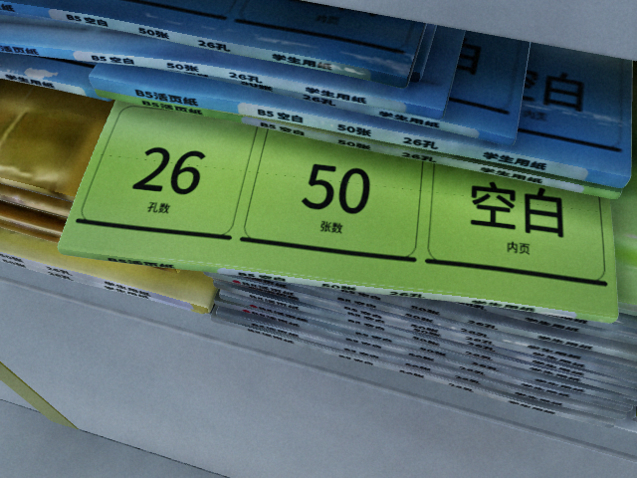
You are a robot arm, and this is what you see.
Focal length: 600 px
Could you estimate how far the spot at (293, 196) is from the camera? 0.207 m
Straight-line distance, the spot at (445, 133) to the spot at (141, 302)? 0.175 m
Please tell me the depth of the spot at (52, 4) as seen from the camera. 0.206 m
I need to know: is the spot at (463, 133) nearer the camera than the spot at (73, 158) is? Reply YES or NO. YES
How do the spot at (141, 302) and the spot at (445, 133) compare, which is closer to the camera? the spot at (445, 133)
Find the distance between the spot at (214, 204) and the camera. 0.206 m
